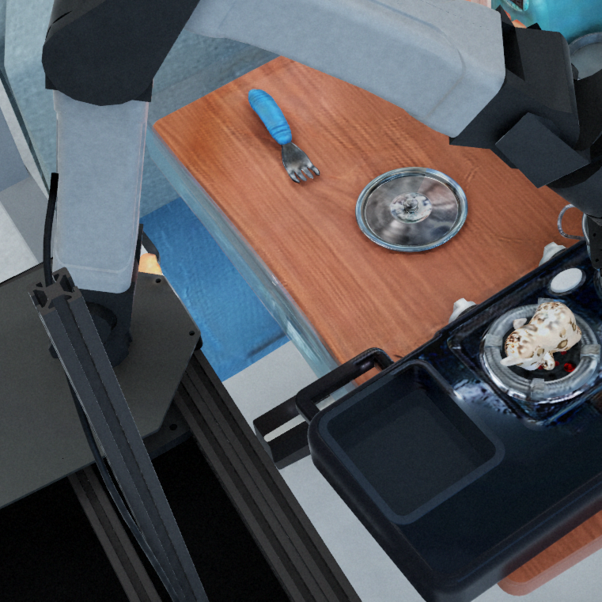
How wide is the silver lid, so I know how far to open the claw? Don't use digits. Answer: Ten centimetres
How far is the silver lid from where the picture was taken? Don't use digits. Answer: One hundred twelve centimetres
I need the actual distance from the spotted toy seen at column 549, row 316 to the silver lid seen at column 422, row 201, not the on-screen one. Don't use digits. Answer: Twenty-two centimetres
